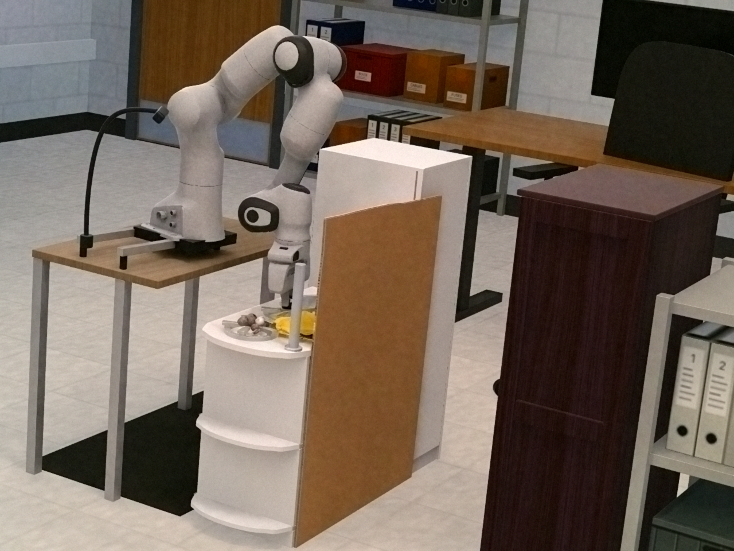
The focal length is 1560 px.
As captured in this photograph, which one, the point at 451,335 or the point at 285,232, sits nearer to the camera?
the point at 285,232

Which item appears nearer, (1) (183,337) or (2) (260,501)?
(2) (260,501)

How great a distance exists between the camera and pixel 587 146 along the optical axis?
530.5cm

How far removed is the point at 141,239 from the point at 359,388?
72.6 centimetres

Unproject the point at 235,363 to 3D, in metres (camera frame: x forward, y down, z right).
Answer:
(3.736, 0.211, -0.314)

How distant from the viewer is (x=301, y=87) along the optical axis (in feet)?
12.127

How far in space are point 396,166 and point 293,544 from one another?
3.233 ft

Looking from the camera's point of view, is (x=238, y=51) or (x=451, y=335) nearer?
(x=238, y=51)

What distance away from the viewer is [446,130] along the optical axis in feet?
17.611

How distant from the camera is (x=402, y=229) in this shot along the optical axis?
12.796 ft

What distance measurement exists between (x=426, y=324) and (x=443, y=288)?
0.122m

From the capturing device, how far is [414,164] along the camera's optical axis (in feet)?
13.119

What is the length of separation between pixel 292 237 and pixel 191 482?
0.755 metres

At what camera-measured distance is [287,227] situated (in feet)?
12.364

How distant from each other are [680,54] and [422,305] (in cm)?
147.7

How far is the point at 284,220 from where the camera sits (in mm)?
3765

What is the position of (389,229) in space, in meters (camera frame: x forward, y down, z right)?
(3.837, -0.112, 0.054)

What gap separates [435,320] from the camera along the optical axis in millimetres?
4201

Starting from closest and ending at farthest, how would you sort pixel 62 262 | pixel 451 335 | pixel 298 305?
pixel 298 305
pixel 62 262
pixel 451 335

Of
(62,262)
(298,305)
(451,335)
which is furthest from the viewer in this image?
(451,335)

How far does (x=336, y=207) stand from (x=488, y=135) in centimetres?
137.4

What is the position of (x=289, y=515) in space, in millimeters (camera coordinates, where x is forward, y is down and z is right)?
(3737, 573, -186)

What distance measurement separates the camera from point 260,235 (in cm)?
426.9
